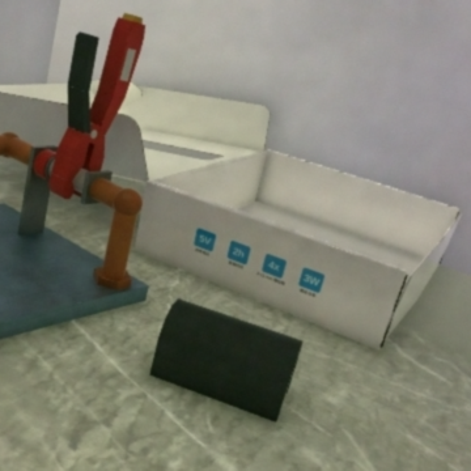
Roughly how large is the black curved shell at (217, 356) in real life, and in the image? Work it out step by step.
True size ~ 7.7 cm
Endpoints: (158, 336), (290, 381)
Size in the image = sqrt((290 - 158)**2 + (381 - 336)**2) = 139 px
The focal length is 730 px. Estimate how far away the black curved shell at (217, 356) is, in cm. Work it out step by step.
Distance = focal length * true size / size in the image = 730 * 7.7 / 139 = 40.4 cm
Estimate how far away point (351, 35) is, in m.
0.80
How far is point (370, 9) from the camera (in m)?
0.79
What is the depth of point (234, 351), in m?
0.40
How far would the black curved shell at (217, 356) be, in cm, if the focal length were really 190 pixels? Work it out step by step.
Distance = focal length * true size / size in the image = 190 * 7.7 / 139 = 10.5 cm
